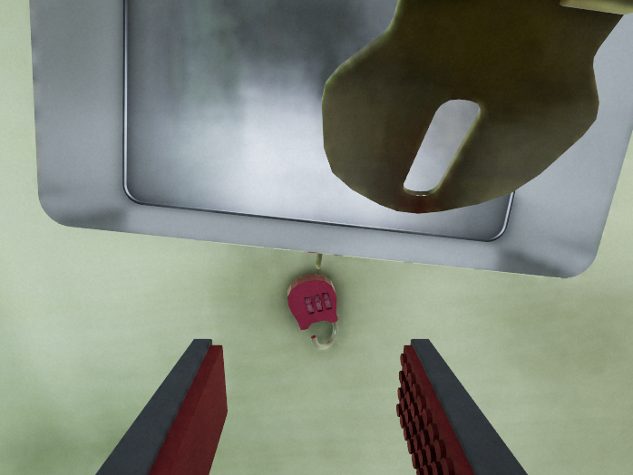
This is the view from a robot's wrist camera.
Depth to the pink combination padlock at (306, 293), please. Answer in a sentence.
That's 8.9 in.
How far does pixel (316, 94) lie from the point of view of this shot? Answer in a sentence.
It's about 8.4 in away.
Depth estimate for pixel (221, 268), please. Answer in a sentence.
Pixel (221, 268) sits about 9.2 in away.
